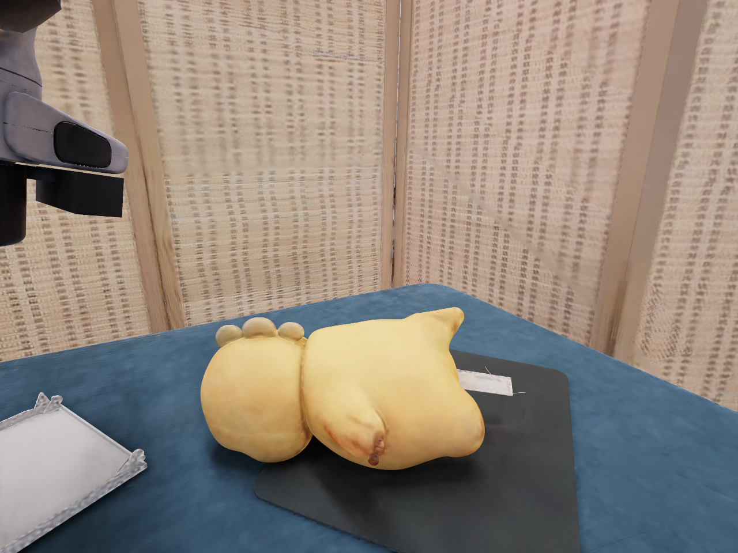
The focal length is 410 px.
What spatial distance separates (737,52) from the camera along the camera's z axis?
511mm

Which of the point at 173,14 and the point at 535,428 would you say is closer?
the point at 535,428

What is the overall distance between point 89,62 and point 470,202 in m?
0.673

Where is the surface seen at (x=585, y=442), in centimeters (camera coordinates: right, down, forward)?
(17.6, 13.5, 33.6)

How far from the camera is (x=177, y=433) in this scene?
0.343 meters

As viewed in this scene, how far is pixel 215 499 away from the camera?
0.280 m

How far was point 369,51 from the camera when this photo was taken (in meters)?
0.837

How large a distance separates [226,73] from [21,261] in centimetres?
45.5

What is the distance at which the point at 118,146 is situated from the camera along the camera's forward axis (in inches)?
10.56

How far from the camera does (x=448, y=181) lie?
0.828m

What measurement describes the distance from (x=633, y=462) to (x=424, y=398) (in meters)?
0.184

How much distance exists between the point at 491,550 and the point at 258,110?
2.490 ft

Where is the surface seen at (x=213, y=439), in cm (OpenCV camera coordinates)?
(-12.6, 13.3, 33.6)

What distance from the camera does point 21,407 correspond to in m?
0.376

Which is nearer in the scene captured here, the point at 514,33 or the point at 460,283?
the point at 514,33

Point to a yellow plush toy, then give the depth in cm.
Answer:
[396, 386], 26.9 cm

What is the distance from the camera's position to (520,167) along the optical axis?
0.702 metres

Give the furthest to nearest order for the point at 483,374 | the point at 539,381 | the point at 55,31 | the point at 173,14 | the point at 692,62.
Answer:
the point at 173,14 > the point at 55,31 > the point at 692,62 > the point at 539,381 > the point at 483,374
